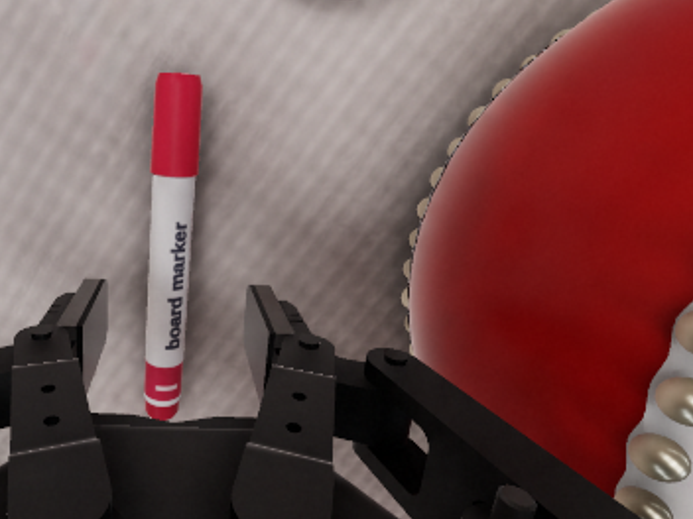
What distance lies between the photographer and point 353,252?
215mm

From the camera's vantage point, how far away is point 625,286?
122 millimetres

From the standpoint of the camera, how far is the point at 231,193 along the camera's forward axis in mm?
189

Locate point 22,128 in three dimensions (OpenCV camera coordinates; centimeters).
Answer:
(-12.5, -5.1, 15.2)

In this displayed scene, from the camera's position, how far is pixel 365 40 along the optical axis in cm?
18.9

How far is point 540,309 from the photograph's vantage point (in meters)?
0.134

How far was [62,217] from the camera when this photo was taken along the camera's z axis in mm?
167

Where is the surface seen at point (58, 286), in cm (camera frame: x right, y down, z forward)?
(-12.4, 1.1, 17.5)

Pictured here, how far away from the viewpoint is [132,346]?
19.5 centimetres

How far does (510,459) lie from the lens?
9.3 cm

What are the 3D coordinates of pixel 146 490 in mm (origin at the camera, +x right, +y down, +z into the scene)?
(-30, 33, 65)

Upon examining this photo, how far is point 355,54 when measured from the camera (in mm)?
189
